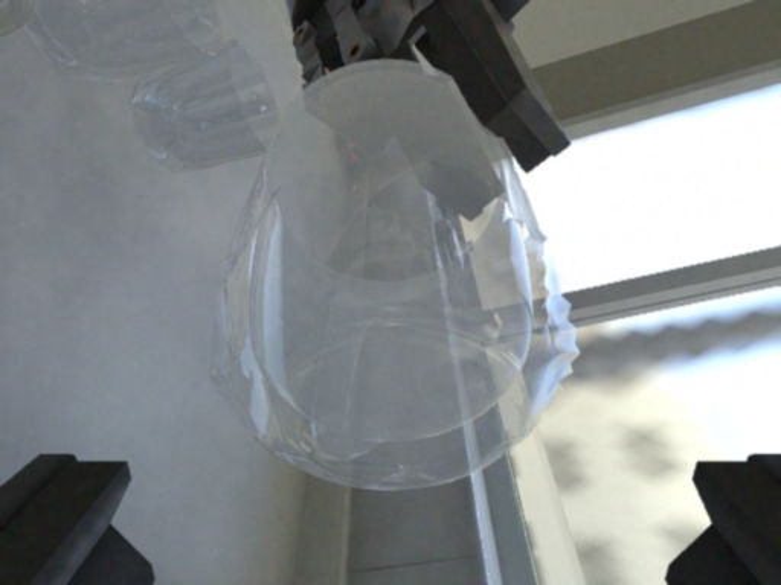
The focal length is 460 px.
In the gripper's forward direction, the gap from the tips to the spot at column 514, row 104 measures 0.04 m.
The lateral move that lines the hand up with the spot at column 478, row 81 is 0.02 m right.
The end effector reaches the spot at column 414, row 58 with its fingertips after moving 0.00 m right, 0.07 m up and 0.08 m forward.
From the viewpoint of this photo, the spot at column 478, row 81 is 0.11 m away.
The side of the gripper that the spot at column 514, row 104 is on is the right.
